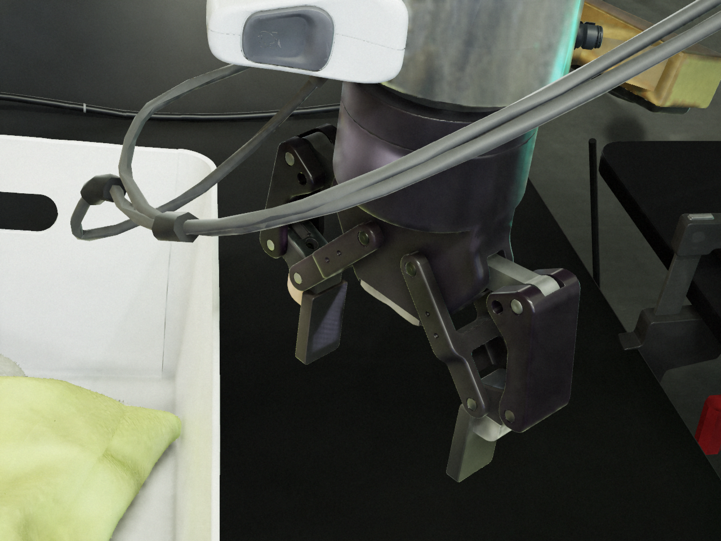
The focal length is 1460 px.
The spot at pixel (667, 305) lies at roughly 105.2 centimeters from the camera.
From the look of it, the black cable @ (63, 104) is 122.3 centimeters from the camera.
Seen from the camera, of the spot at pixel (284, 87) and the spot at pixel (43, 173) the further one is the spot at pixel (284, 87).
The camera sees the spot at pixel (249, 134) at a depth of 124.6 centimeters.
A string stretched from the black cable @ (63, 104) to the spot at pixel (284, 87) would measure 20.7 centimeters.
